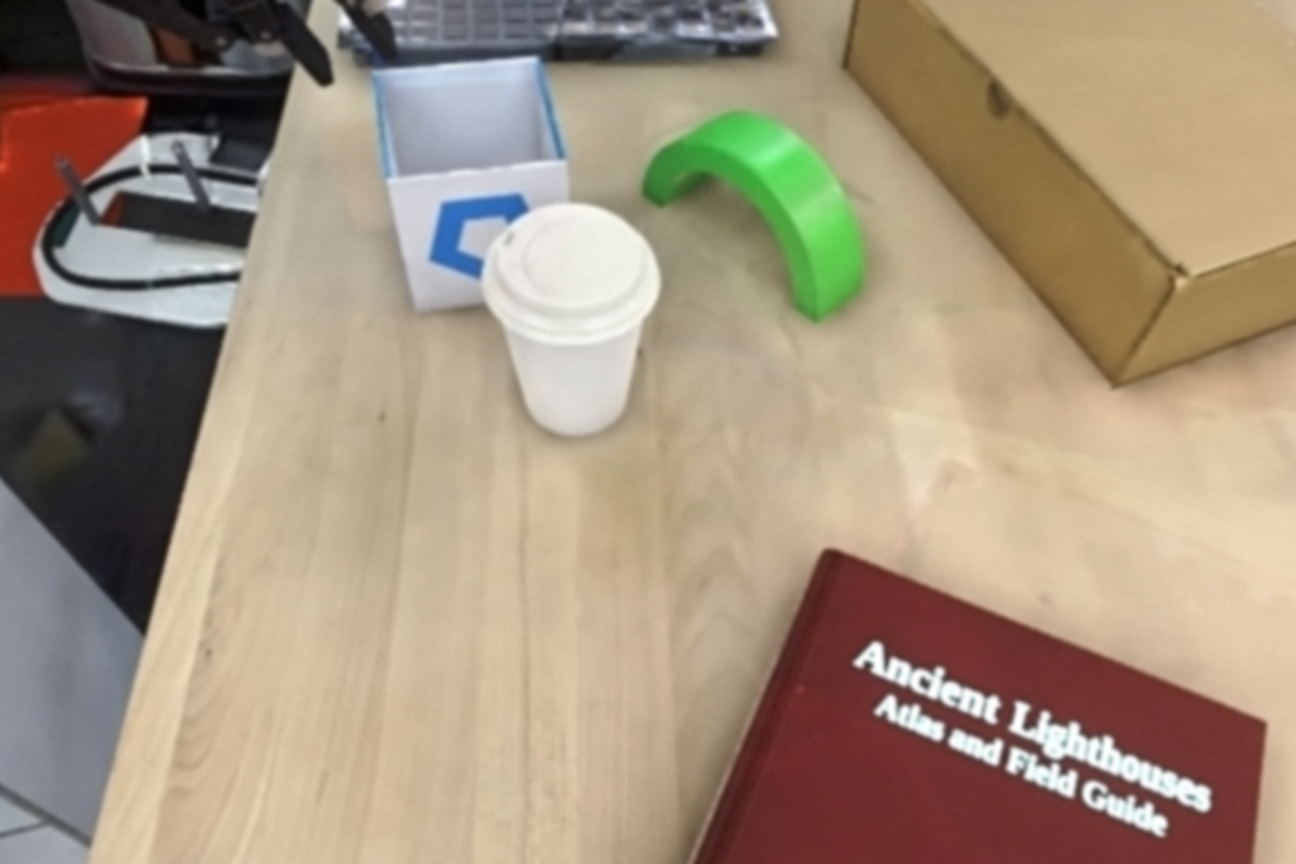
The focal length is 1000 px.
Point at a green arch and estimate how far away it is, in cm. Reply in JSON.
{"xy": [761, 141], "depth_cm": 55.3}
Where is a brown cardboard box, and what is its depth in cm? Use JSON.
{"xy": [1203, 105], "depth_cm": 57.2}
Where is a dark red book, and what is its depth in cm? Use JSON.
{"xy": [925, 809], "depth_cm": 38.6}
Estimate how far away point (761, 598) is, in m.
0.48
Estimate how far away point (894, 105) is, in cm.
67.2
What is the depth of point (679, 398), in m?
0.54
